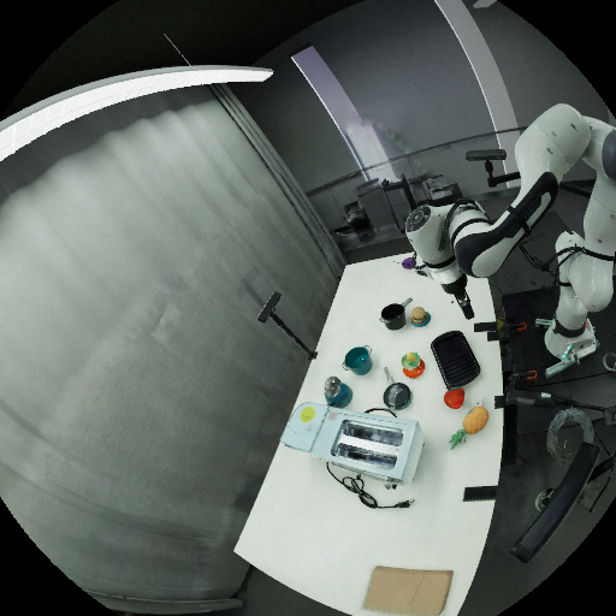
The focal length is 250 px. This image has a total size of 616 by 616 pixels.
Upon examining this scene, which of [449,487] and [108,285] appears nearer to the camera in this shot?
[449,487]

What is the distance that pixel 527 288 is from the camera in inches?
60.30

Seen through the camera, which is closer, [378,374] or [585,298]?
[585,298]

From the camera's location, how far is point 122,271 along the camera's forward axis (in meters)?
0.955

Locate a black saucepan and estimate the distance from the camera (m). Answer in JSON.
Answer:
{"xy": [389, 317], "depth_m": 1.190}

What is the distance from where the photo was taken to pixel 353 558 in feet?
1.709

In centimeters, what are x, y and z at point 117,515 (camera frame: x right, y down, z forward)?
(-85.8, 93.4, 59.4)

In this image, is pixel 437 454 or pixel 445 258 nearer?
pixel 445 258

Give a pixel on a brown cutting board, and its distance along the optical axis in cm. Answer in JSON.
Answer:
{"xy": [381, 575], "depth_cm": 42.8}

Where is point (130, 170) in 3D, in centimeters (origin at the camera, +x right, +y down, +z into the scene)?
(-96.8, -75.2, 96.7)

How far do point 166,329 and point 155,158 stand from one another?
3.396 ft

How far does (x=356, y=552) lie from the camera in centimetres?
53.4

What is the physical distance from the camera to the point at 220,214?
1.537 metres

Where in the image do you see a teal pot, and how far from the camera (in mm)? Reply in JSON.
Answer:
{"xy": [361, 355], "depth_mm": 1124}

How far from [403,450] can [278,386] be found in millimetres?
1195

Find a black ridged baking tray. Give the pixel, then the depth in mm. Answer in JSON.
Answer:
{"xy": [461, 366], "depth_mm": 831}

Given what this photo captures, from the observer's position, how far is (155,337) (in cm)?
104.8

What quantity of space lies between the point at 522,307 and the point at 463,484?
0.716m

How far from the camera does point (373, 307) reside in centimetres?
132.1

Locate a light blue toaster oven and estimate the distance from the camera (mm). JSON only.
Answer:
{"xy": [332, 438], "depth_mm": 716}

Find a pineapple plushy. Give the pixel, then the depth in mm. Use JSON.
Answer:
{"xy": [478, 420], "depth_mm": 606}

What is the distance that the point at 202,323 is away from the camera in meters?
1.276

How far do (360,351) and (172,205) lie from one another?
1.306 metres
